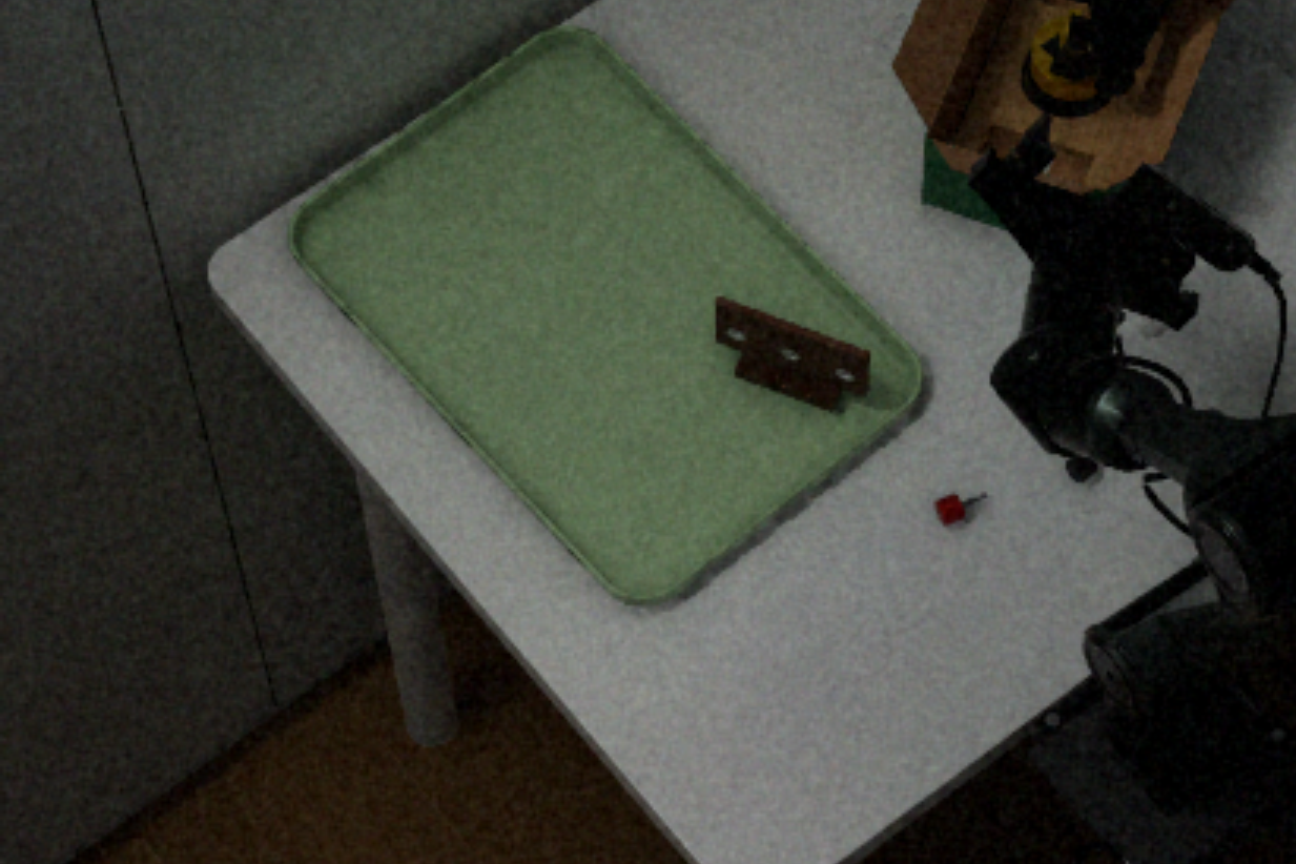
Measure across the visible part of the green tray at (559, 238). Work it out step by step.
Actual size ≈ 26.2 cm
Edges: (465, 441), (741, 180)
Size in pixels = √((741 - 465)² + (441 - 180)²) = 380 px
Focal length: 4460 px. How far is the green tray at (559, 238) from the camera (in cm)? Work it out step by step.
Distance = focal length × actual size / size in pixels = 4460 × 26.2 / 380 = 307.5 cm
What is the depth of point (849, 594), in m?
2.865
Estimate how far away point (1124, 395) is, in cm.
249.9
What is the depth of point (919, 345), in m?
2.947
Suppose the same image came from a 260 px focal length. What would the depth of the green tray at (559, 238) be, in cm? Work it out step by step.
Distance = focal length × actual size / size in pixels = 260 × 26.2 / 380 = 17.9 cm
